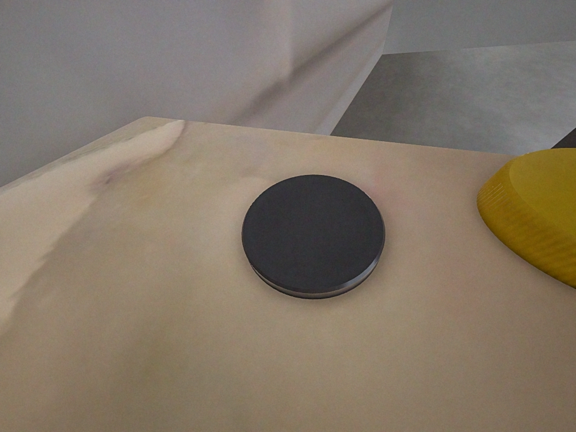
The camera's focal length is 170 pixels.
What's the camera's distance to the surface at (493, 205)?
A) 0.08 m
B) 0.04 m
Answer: A
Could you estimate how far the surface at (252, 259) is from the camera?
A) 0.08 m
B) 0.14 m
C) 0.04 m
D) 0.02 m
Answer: A
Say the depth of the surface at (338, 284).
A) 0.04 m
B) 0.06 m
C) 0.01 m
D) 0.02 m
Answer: B
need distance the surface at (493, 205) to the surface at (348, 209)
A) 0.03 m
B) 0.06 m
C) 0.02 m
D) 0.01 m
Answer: B
